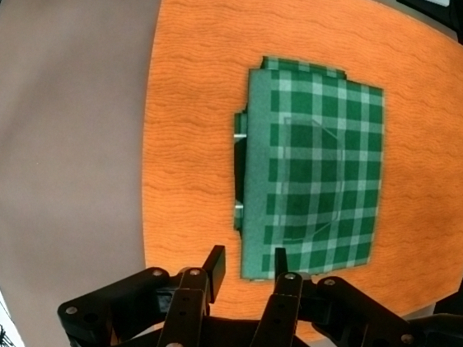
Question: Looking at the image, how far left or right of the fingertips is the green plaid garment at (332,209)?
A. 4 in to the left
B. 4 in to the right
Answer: B.

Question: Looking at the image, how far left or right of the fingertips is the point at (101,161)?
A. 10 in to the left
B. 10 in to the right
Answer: A.

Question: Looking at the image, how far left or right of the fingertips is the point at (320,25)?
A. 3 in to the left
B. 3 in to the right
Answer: B.

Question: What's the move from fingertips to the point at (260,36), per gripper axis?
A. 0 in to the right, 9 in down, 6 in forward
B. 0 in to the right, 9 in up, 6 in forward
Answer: B.

